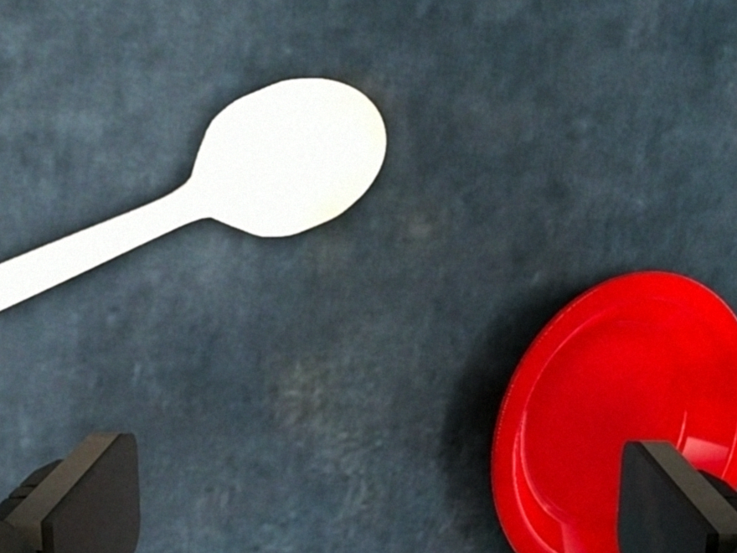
> Find the depth of the surface at 353,524. Answer in inches. Digits only.
9
> Quick one: depth of the white spoon seen at 292,161? Answer in inches. Digits only.
8
> What is the depth value of the surface at 383,263? Answer in inches. Digits only.
9
